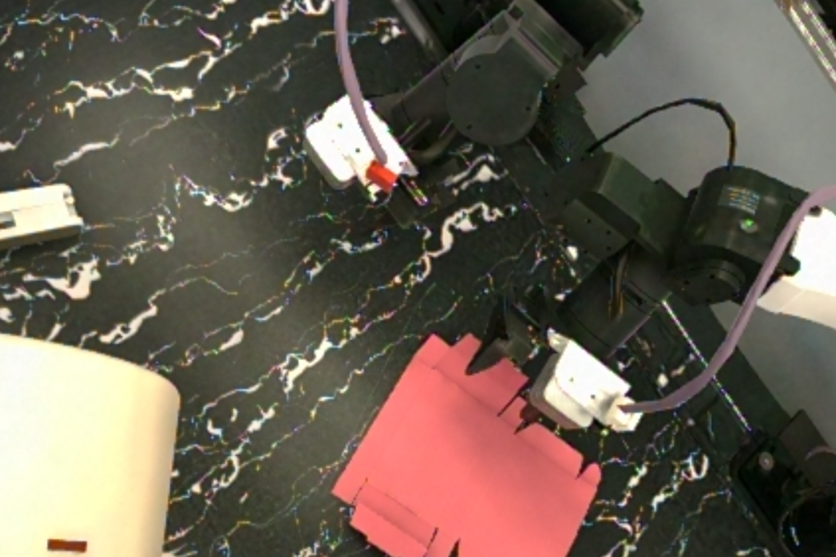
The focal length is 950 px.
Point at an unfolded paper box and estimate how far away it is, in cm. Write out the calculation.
Location: (437, 473)
Edges: (379, 414), (576, 534)
Apparent size = √((576 - 379)² + (534 - 414)²) = 231 px
True size ≈ 22.8 cm
Depth = focal length · true size / apparent size = 950 · 22.8 / 231 = 93.8 cm
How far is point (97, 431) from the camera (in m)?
0.53
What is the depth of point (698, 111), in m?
1.12
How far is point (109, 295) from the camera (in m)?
0.78
